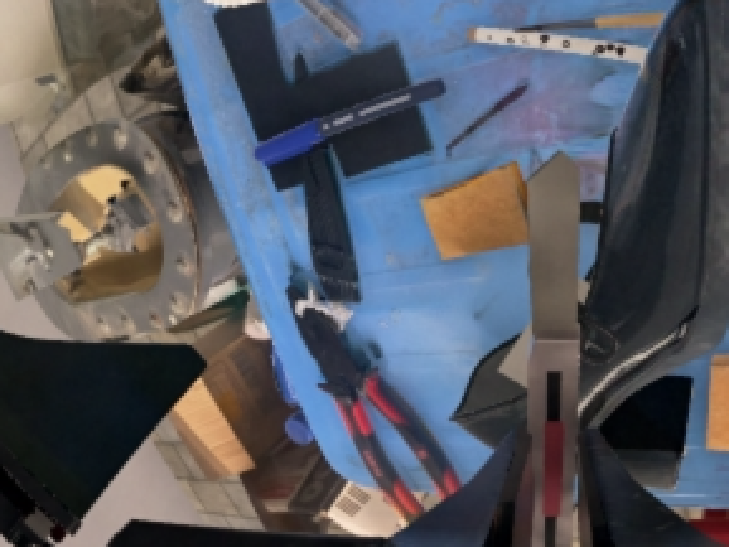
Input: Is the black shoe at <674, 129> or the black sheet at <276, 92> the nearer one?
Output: the black shoe
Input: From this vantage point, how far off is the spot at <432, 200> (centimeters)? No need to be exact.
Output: approximately 31 centimeters
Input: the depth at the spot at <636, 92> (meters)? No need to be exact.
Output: approximately 0.18 meters
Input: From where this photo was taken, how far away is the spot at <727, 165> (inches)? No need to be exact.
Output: approximately 6 inches
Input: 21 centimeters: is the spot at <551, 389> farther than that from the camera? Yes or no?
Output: no
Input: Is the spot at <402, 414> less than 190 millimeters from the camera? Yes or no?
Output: no
